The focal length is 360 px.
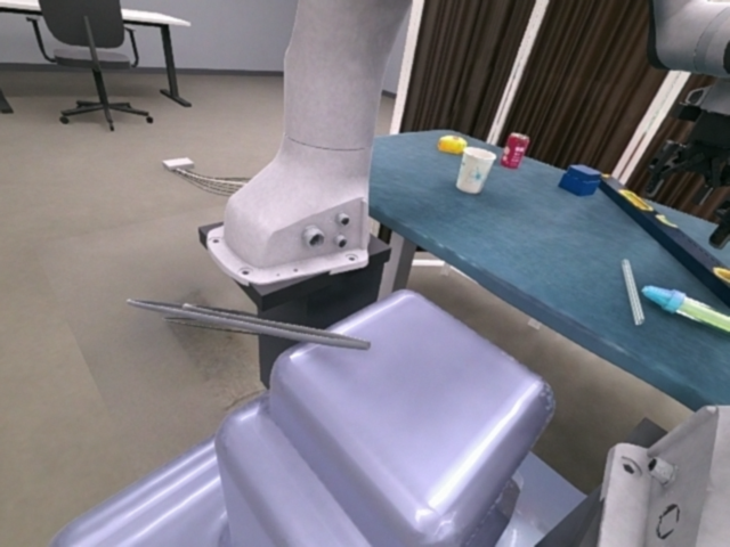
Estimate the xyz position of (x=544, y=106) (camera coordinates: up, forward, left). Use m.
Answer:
(0.604, 1.315, -0.650)

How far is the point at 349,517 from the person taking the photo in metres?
0.285

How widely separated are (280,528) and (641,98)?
144.3cm

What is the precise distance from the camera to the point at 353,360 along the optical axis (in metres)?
0.326

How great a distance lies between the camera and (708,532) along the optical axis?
0.630ft

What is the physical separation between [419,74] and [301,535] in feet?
4.565

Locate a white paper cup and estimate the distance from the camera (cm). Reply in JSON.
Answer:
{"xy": [473, 172], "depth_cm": 76.6}

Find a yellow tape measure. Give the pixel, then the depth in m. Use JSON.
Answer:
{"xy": [444, 143], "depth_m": 1.022}

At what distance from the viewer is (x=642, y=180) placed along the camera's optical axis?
119.2cm

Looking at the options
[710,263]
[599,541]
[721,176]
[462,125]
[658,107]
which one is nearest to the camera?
[599,541]

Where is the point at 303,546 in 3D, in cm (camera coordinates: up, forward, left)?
(-20.7, 27.6, 4.6)

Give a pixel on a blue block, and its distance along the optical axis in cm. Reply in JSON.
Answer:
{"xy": [570, 180], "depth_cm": 88.5}

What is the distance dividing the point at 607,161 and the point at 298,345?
1.335 m

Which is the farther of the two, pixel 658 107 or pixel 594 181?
pixel 658 107

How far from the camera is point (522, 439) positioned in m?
0.295

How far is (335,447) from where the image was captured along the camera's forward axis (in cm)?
27.5

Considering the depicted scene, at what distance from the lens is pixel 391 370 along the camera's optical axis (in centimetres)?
32.3

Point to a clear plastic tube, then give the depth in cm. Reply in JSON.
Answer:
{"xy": [637, 305], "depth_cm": 50.0}

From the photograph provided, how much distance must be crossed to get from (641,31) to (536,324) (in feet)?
3.548

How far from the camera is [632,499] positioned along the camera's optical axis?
26.4 centimetres

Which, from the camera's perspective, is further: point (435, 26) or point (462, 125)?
point (462, 125)
